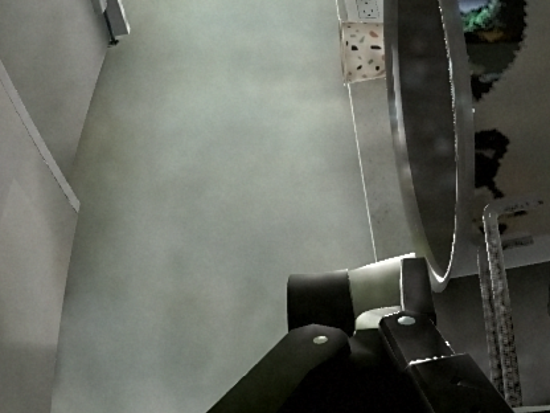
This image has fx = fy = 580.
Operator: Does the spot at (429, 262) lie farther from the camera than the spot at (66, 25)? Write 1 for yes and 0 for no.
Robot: 0
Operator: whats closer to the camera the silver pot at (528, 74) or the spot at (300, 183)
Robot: silver pot at (528, 74)
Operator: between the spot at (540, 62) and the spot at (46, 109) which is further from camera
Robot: spot at (46, 109)
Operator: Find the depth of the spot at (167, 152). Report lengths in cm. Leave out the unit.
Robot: 83.0
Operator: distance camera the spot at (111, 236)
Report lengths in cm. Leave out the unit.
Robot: 75.3
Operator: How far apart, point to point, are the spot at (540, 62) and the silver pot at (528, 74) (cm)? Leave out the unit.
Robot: 0.6
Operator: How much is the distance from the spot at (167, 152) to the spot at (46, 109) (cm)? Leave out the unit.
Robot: 18.7
